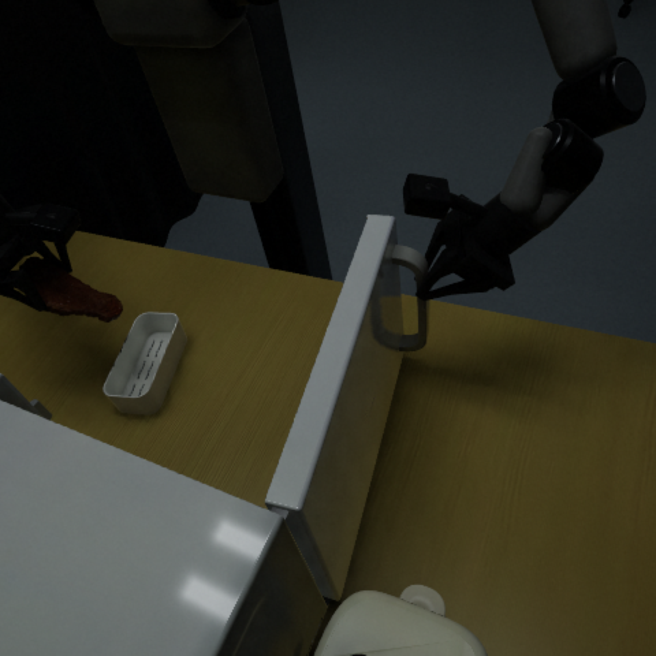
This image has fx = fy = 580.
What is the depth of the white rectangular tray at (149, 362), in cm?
88.6
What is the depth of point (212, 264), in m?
1.023
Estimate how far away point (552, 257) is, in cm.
180.9
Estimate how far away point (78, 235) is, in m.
1.159
